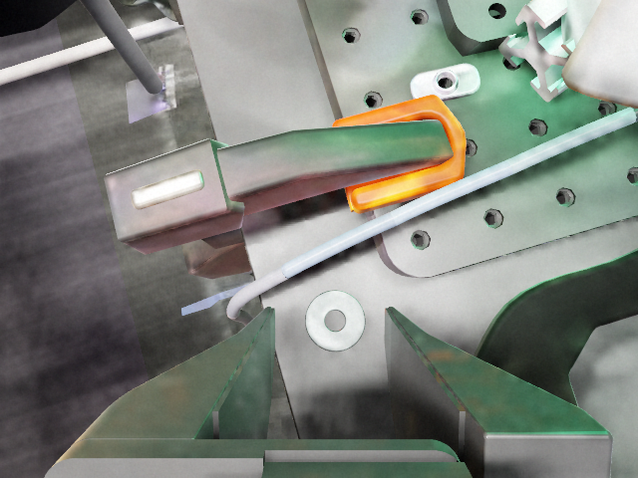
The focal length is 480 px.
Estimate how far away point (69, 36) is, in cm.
110.7
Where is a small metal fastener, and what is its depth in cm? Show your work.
Location: (470, 79)
Edges: (410, 91), (479, 77)
Apparent span = √((479 − 410)² + (91 − 77)²) = 70 px
Real span ≈ 2.4 cm
Depth = focal length × real span ÷ apparent span = 480 × 2.4 ÷ 70 = 16.5 cm
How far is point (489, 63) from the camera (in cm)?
16.7
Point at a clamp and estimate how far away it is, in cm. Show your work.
Location: (367, 155)
Edges: (115, 230), (465, 161)
Apparent span = √((465 − 115)² + (230 − 161)²) = 357 px
Real span ≈ 10.5 cm
Depth = focal length × real span ÷ apparent span = 480 × 10.5 ÷ 357 = 14.1 cm
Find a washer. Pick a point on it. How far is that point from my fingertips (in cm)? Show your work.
Where the fingertips would meet: pixel (329, 325), depth ≈ 15.2 cm
Washer: pixel (354, 313), depth ≈ 16.1 cm
Forward = object depth − fingertip depth = 16.1 − 15.2 = 0.9 cm
Right of the fingertips ≈ 0.8 cm
Down from the fingertips ≈ -0.3 cm
Straight-line distance = √(forward² + right² + down²) = √(0.9² + 0.8² + (-0.3)²) = 1.2 cm
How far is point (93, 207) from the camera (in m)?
1.038
